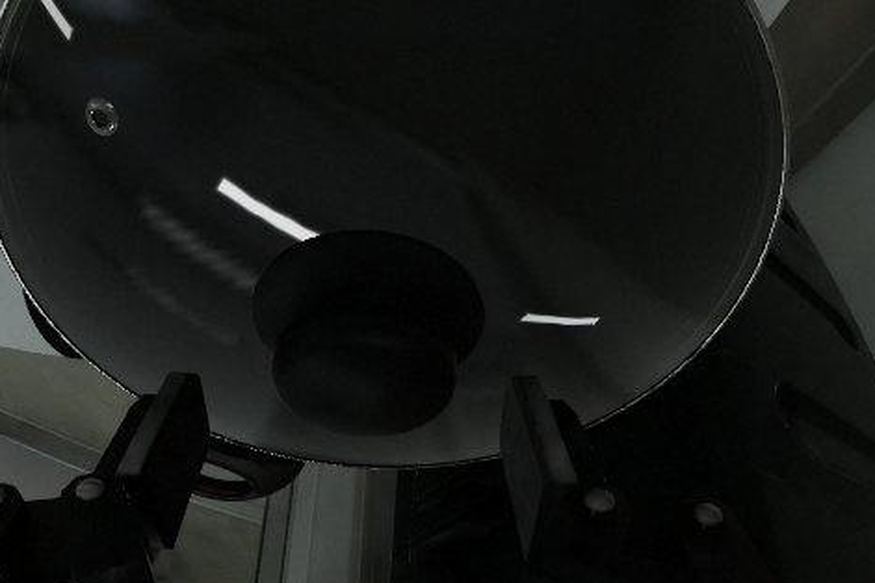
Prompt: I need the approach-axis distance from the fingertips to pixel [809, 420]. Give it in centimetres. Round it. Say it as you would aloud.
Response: eighteen centimetres

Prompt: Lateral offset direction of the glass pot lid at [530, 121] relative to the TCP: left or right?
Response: right

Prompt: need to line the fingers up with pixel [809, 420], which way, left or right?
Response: right

